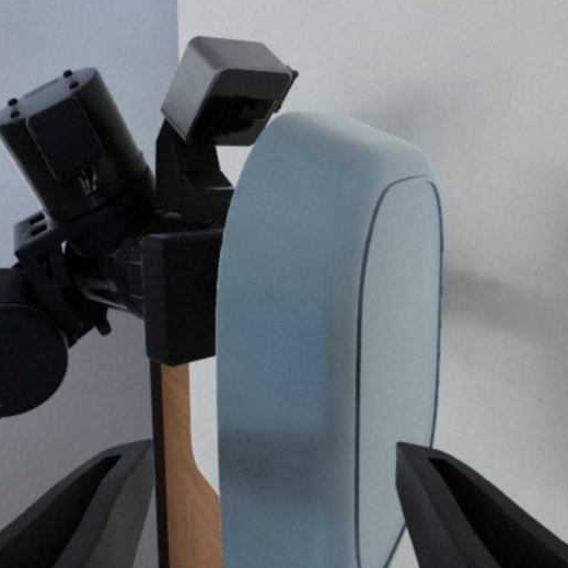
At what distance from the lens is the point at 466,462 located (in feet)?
1.149

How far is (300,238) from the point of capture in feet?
0.442

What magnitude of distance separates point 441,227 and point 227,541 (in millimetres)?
124

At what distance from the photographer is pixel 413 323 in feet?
0.635

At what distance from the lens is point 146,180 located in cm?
34.0

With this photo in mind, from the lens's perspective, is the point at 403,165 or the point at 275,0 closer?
the point at 403,165

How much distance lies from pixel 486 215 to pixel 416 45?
10.1cm

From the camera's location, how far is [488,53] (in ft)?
1.020

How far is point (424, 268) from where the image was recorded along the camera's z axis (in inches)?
8.02

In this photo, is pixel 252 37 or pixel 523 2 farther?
pixel 252 37

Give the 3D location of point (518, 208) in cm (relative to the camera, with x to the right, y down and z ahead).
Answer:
(10.1, -3.3, 30.3)

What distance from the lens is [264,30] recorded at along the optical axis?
1.737 feet

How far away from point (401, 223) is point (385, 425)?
0.049 m

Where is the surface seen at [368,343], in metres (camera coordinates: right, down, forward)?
(0.018, 0.013, 0.150)

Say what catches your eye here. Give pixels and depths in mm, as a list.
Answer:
- grey blue tray (297, 495): 140 mm

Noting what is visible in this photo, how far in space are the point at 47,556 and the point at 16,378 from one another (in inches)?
10.29

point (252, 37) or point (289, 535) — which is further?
point (252, 37)

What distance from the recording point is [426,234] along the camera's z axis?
8.02 inches
